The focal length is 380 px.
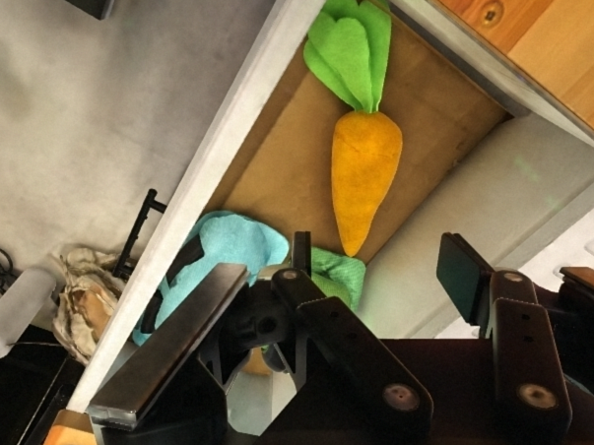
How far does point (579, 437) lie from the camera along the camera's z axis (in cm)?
6.9

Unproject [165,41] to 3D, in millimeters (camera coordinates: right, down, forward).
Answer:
(-223, -305, 651)

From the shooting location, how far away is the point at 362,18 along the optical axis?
0.20 metres

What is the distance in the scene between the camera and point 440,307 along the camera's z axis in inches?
9.08

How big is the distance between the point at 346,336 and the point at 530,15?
0.409 feet

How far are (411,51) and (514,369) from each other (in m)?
0.19

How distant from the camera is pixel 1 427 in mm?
850

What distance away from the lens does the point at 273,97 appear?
221mm

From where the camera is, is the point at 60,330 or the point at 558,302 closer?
the point at 558,302

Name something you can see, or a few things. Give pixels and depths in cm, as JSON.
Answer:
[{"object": "light grey cylinder", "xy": [13, 310], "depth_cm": 80.5}, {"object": "carrot plushie", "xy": [338, 37], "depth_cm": 19.7}]

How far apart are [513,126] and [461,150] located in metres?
0.03

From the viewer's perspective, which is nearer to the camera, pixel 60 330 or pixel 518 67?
pixel 518 67

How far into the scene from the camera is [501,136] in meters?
0.25

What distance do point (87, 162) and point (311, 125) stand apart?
687mm

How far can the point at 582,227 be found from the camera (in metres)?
0.18

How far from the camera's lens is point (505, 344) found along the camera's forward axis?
85 millimetres

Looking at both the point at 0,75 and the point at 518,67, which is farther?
the point at 0,75

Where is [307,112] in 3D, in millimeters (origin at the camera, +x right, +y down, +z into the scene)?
(6, -65, 228)
